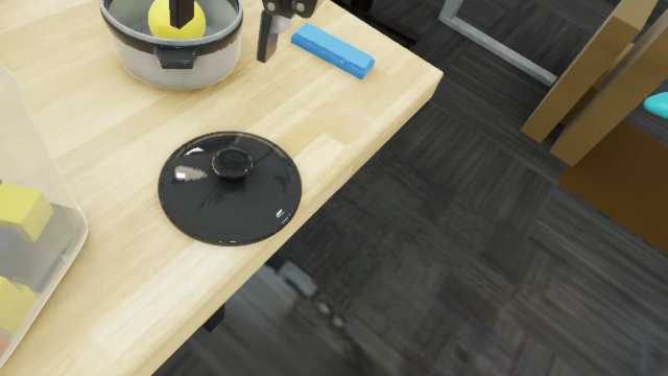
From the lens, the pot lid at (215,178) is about 13.7 inches away.
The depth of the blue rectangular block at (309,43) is 19.2 inches.
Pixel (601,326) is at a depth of 49.6 inches.
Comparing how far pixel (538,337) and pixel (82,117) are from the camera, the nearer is pixel (82,117).
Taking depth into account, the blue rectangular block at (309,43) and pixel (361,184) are 35.8 inches apart.
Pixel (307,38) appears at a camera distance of 19.1 inches.
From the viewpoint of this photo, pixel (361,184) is 54.2 inches away.
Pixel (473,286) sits 49.0 inches from the camera.
